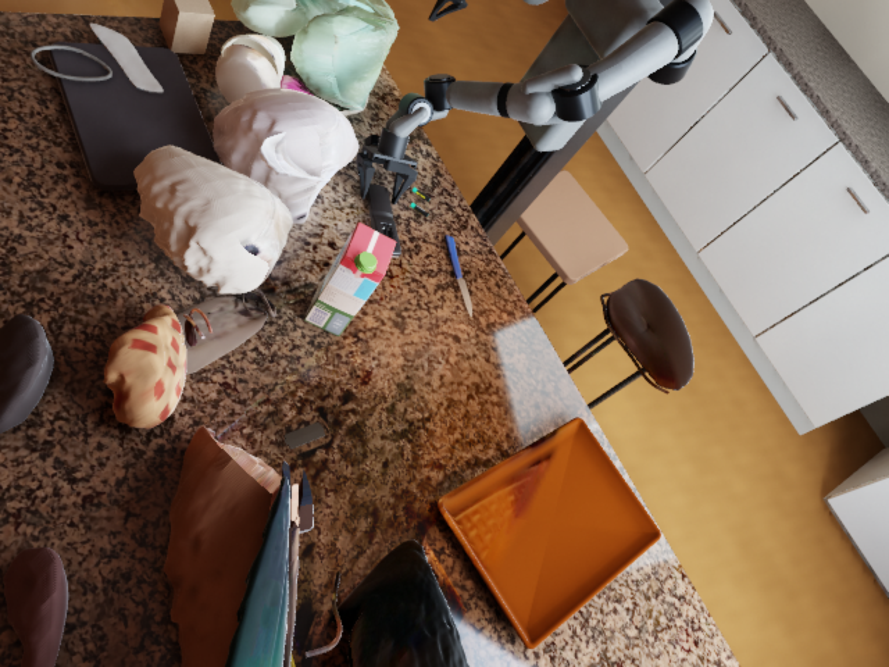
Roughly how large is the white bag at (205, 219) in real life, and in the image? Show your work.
Real size ≈ 24.7 cm
Edge pixels: (136, 181), (277, 259)
Size in pixels = sqrt((277 - 136)^2 + (259 - 181)^2) = 161 px
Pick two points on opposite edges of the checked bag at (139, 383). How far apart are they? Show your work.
Real size ≈ 18.1 cm
Edge pixels: (121, 422), (174, 312)
Size in pixels = sqrt((174 - 121)^2 + (422 - 312)^2) = 122 px
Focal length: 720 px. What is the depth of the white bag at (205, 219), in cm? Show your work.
Depth = focal length * real size / size in pixels = 720 * 24.7 / 161 = 110.5 cm
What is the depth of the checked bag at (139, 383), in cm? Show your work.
Depth = focal length * real size / size in pixels = 720 * 18.1 / 122 = 106.8 cm
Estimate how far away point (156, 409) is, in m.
1.018
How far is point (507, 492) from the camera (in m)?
1.300
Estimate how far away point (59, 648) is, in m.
0.853
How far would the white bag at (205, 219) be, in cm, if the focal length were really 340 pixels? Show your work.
Depth = focal length * real size / size in pixels = 340 * 24.7 / 161 = 52.2 cm
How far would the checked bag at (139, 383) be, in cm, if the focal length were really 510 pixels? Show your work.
Depth = focal length * real size / size in pixels = 510 * 18.1 / 122 = 75.7 cm
